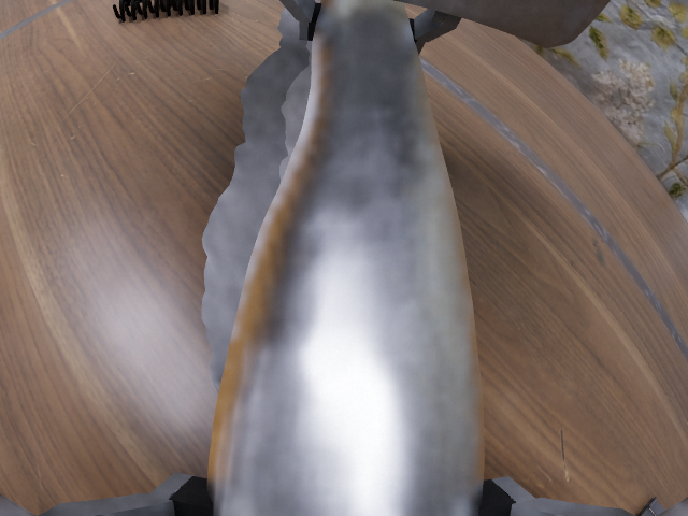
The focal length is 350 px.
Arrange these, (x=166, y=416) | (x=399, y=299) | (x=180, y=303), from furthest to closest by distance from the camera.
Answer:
(x=180, y=303)
(x=166, y=416)
(x=399, y=299)

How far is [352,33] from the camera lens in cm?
11.4

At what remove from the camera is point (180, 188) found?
18.5cm

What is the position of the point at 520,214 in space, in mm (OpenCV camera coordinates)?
(134, -33, 241)

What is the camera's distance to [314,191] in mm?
82

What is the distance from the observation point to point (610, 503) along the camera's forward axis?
0.159 metres

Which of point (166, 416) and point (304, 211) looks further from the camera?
point (166, 416)

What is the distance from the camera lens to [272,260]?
0.253ft

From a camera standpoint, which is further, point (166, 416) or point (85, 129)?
point (85, 129)

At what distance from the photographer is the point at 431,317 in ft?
0.218

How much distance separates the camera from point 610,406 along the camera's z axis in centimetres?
19.1

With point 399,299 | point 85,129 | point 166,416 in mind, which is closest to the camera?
point 399,299

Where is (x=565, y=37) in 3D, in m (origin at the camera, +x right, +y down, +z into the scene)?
(0.106, -0.106, 0.120)

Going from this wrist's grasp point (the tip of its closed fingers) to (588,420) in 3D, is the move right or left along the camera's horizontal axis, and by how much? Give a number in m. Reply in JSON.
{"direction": "right", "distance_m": 0.171}

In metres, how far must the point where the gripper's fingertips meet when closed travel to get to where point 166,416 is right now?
0.105

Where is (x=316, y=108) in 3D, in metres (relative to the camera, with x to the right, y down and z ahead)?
(-0.009, -0.047, 0.102)

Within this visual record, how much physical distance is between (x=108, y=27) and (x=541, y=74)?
0.516m

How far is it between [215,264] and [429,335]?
7.5 centimetres

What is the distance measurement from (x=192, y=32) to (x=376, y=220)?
29.7 cm

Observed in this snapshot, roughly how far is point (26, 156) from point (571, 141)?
50.2 cm

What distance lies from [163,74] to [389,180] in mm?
239

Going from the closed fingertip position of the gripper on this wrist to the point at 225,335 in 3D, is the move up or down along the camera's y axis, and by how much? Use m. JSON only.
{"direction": "up", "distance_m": 0.039}

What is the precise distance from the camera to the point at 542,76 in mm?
370

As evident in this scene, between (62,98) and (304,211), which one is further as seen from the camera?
(62,98)

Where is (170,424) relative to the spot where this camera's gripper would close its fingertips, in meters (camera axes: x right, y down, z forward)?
(-0.080, 0.014, 0.064)

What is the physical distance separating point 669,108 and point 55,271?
652mm

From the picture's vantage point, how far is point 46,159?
0.556 feet
